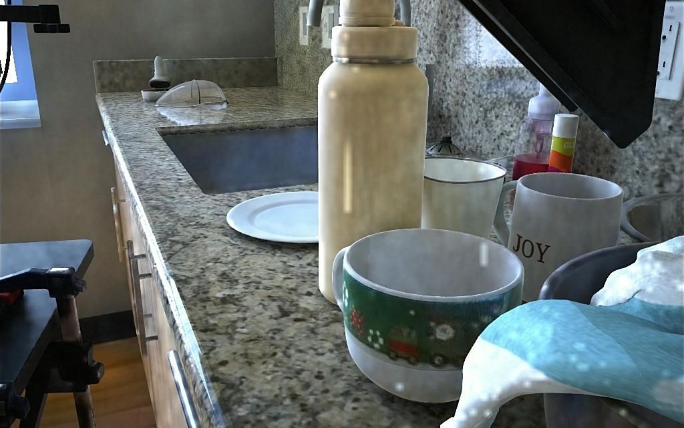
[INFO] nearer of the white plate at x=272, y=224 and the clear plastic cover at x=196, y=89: white plate
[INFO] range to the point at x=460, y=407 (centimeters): 25.1
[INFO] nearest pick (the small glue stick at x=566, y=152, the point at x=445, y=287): point at x=445, y=287
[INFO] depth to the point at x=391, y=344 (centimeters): 36.0
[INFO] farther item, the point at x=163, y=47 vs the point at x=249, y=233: point at x=163, y=47
